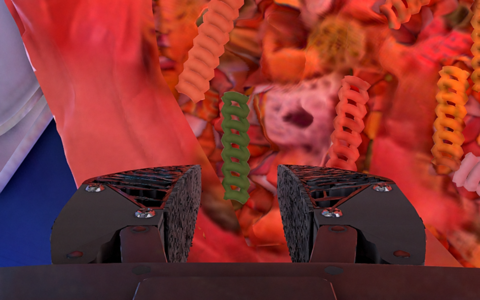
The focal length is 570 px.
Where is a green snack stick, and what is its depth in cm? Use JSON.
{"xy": [232, 123], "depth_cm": 25.6}
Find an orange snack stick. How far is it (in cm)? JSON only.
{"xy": [198, 65], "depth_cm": 25.7}
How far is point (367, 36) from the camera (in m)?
0.264
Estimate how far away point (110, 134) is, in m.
0.256
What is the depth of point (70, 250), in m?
0.109
